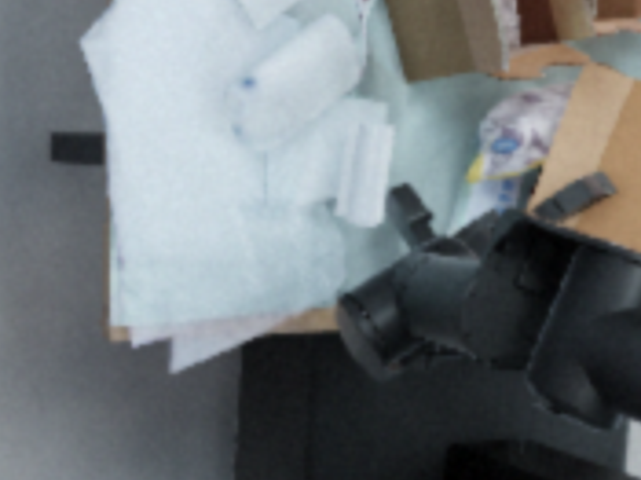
| point-to-point distance the carton at (448, 20)–the surface at (34, 265) | 74.1 centimeters |
| the carton at (448, 20) depth | 113.6 centimeters |
| the surface at (507, 478) / the surface at (67, 1) distance | 86.5 centimeters |
| range to the surface at (34, 265) | 160.8 centimeters |
| greater camera distance (the surface at (67, 1), the surface at (624, 207)) | the surface at (67, 1) |
| 3D distance between the surface at (313, 126) and the surface at (280, 82) | 6.8 centimeters |
| the surface at (507, 478)/the surface at (166, 283) farther from lens | the surface at (507, 478) |
